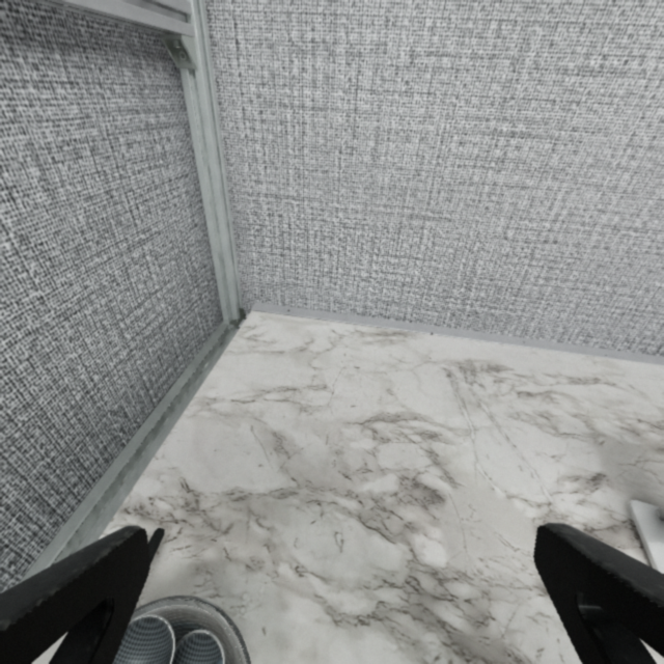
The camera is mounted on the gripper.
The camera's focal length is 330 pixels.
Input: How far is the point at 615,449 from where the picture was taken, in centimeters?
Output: 38.4 cm
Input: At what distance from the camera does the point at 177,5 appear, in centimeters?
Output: 34.0 cm
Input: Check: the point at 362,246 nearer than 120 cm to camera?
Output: Yes
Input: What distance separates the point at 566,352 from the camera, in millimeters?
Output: 551 mm
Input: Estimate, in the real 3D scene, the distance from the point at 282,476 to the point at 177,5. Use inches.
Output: 19.7 in
